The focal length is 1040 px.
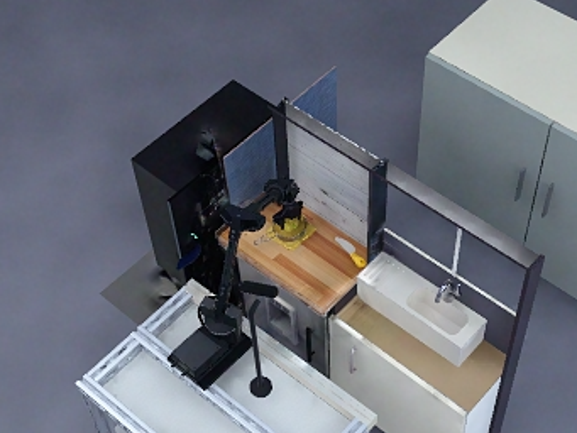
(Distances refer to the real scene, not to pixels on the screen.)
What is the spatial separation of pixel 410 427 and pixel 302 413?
44.6 cm

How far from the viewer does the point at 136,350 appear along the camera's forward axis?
280.6cm

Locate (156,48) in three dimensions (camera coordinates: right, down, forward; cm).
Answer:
(-53.9, -68.8, 428.4)

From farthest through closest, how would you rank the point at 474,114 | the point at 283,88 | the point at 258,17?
the point at 258,17 → the point at 283,88 → the point at 474,114

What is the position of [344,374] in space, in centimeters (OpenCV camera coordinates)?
(16.6, 46.9, 307.3)

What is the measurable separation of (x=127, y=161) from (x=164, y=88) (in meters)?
0.394

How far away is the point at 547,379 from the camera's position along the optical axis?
10.671 ft

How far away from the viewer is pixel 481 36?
3.191 m

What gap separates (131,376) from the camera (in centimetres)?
277.0

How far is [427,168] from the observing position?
351.2 centimetres

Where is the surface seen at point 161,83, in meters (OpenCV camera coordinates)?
(-0.503, -0.527, 4.154)

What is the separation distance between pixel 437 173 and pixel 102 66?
1523 mm

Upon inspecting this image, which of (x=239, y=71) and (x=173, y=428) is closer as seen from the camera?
(x=173, y=428)

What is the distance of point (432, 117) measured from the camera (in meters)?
3.317

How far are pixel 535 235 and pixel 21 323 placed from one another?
5.623ft

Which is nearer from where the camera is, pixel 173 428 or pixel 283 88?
pixel 173 428

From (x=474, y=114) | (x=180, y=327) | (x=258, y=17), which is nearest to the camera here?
(x=180, y=327)

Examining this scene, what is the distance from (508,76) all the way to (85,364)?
5.275 feet

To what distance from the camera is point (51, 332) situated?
344.9 cm

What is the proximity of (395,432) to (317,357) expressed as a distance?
32.1 cm

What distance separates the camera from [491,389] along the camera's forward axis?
2.771m

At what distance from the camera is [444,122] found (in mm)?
3291

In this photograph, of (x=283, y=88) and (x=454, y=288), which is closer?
(x=454, y=288)
